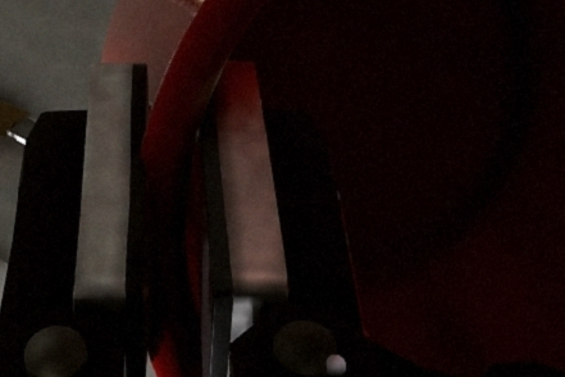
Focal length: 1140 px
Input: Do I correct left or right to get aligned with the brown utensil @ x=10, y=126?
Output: left
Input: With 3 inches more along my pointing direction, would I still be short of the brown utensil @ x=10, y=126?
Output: yes
